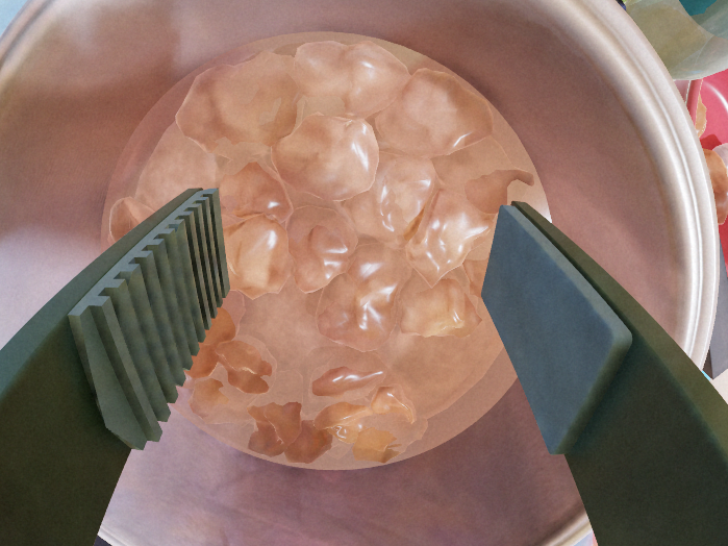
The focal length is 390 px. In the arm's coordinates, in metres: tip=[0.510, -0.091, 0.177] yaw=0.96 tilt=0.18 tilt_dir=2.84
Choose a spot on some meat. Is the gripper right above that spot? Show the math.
Meat: at (362, 66)
Spot straight below the gripper: (368, 188)
Gap right in the picture ≈ -0.005 m
Gap up in the picture ≈ 0.058 m
Picture right, in the arm's axes = (cos(yaw), sin(yaw)) = (cos(0.96), sin(0.96)) = (0.574, 0.819)
Picture up, in the arm's axes = (-sin(yaw), cos(yaw)) = (-0.819, 0.574)
Move = gap right · picture right + gap up · picture up = -0.005 · (0.574, 0.819) + 0.058 · (-0.819, 0.574) = (-0.050, 0.029) m
Goal = tip + move = (0.510, -0.091) + (-0.050, 0.029) = (0.460, -0.062) m
Length of the move = √((-0.050)² + 0.029²) = 0.058 m
Lined up (within 0.02 m)? 0.058 ≥ 0.02, so no
